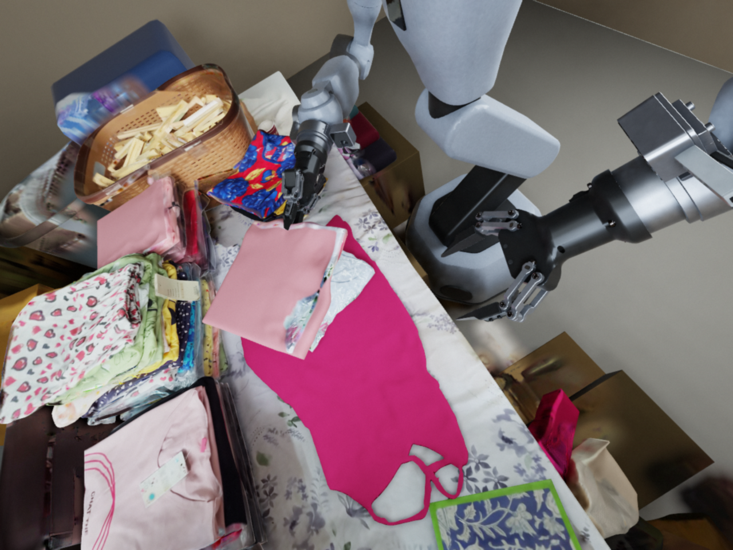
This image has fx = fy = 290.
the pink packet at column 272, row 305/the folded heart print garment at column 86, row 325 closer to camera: The pink packet
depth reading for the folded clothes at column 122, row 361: 21.8 inches
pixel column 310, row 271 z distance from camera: 19.2 inches
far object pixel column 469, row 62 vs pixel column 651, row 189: Pixel column 469, row 62
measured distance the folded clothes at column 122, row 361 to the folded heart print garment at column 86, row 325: 5.1 inches
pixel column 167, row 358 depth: 23.3 inches
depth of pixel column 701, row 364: 40.8 inches
